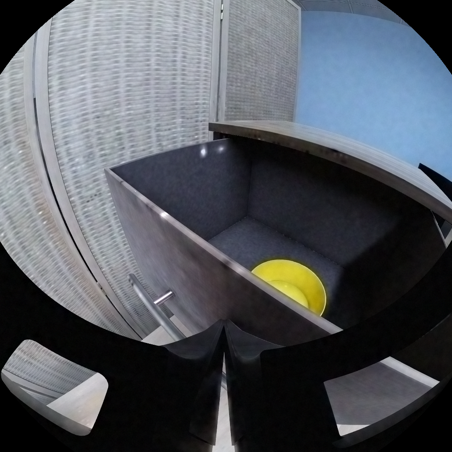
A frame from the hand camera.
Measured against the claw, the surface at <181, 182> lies left.
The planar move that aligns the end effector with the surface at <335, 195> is 0.186 metres to the right and 0.038 metres up.
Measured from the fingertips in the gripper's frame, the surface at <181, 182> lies 0.063 metres to the left, 0.054 metres up and 0.194 metres forward.
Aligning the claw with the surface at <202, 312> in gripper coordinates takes 0.017 metres to the left and 0.018 metres down.
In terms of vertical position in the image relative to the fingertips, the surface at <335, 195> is further up.
